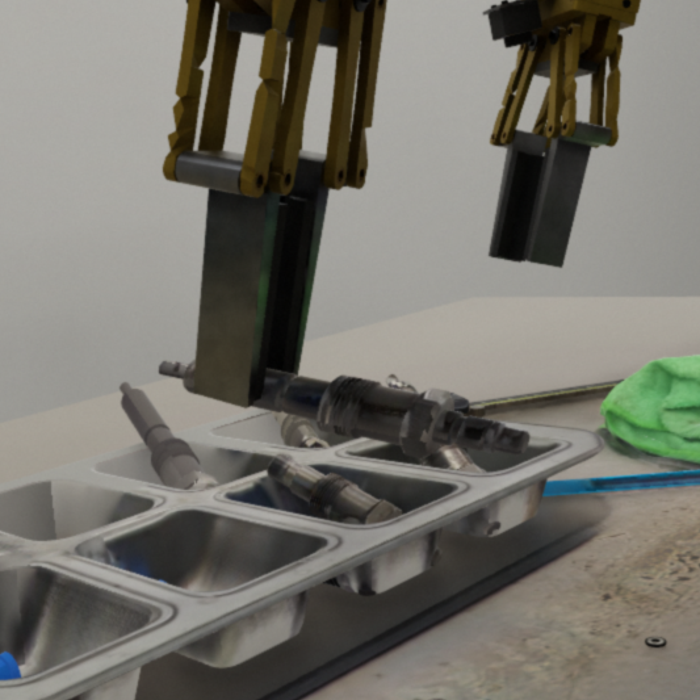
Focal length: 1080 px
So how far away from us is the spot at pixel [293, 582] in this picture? roughly 36.5 cm
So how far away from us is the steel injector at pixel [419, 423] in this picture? roughly 34.6 cm
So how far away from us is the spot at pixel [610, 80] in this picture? roughly 63.9 cm
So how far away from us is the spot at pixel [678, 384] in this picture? roughly 63.9 cm
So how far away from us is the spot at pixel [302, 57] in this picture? roughly 33.0 cm
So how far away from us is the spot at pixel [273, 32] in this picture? roughly 31.3 cm
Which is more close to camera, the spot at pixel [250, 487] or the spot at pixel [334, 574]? the spot at pixel [334, 574]
